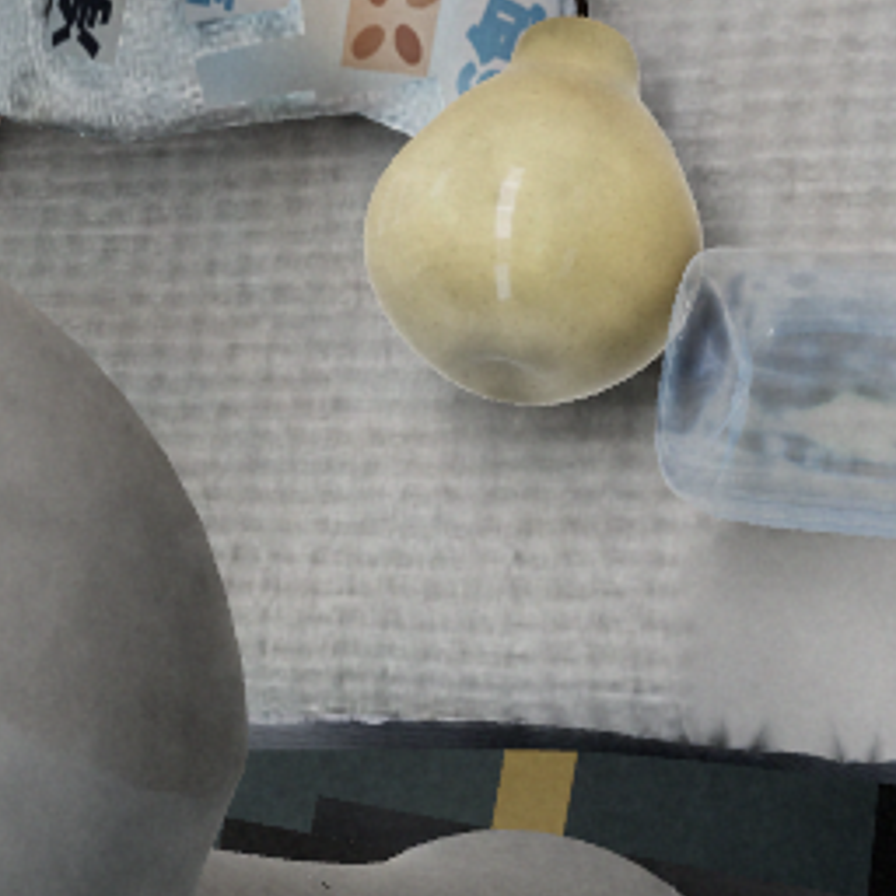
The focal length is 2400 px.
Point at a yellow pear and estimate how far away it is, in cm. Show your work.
Pixel: (561, 159)
Edges: (432, 367), (647, 112)
Apparent size = √((647 - 432)² + (367 - 112)²) = 334 px
Actual size ≈ 7.6 cm
Depth = focal length · actual size / apparent size = 2400 · 7.6 / 334 = 54.6 cm
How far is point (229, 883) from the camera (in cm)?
38.5
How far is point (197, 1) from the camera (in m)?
0.622
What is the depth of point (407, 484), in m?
0.610
